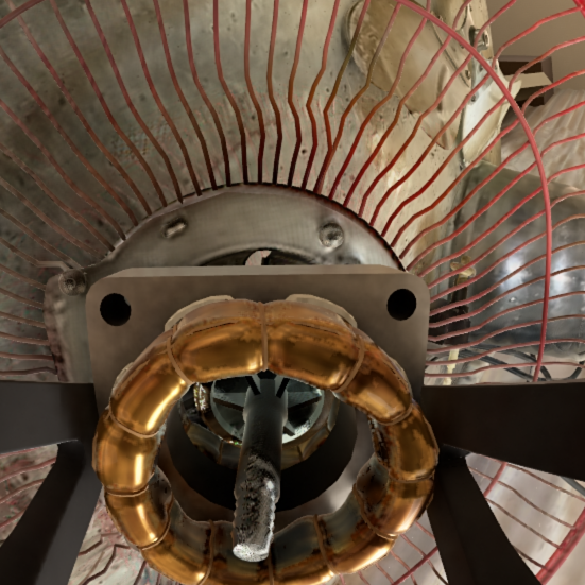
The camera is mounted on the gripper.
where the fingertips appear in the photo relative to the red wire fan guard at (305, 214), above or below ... below
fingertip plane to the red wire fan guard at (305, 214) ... 3 centimetres
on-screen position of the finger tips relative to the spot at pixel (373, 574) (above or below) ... above
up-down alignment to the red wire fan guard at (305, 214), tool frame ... 4 centimetres up
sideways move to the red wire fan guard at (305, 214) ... 1 centimetre to the right
